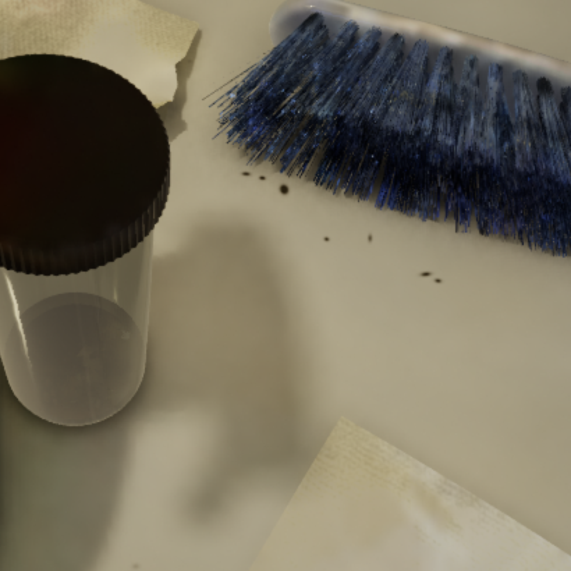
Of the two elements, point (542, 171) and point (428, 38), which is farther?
point (428, 38)

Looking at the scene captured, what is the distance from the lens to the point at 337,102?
10.84 inches

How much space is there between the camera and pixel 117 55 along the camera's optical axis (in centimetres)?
31.4

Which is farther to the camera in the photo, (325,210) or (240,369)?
(325,210)

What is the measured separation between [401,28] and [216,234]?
102mm

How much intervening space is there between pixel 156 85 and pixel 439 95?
105 millimetres

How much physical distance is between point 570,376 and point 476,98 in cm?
10.4

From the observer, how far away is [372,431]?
259 mm

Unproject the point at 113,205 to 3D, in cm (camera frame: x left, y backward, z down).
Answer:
(3.4, -15.5, -1.6)

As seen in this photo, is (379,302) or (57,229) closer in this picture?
(57,229)

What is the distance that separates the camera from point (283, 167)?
11.95 inches

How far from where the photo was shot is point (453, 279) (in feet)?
0.97

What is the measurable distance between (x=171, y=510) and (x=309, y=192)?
13.1 cm

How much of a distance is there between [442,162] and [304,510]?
13.2 centimetres

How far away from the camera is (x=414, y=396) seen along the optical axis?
0.27 m

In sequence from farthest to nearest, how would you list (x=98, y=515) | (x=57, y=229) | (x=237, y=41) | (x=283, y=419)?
(x=237, y=41), (x=283, y=419), (x=98, y=515), (x=57, y=229)

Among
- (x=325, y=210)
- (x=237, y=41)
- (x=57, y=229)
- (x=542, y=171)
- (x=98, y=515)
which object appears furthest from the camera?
(x=237, y=41)

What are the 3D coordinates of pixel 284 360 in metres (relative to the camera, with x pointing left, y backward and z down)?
(0.000, -0.266, 0.025)

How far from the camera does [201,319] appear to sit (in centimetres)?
26.8

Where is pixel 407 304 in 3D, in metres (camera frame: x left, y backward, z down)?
(-0.043, -0.286, 0.007)

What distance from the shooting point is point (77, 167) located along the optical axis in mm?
157

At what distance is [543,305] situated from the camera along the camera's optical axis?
0.30 metres

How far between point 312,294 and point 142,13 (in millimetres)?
142
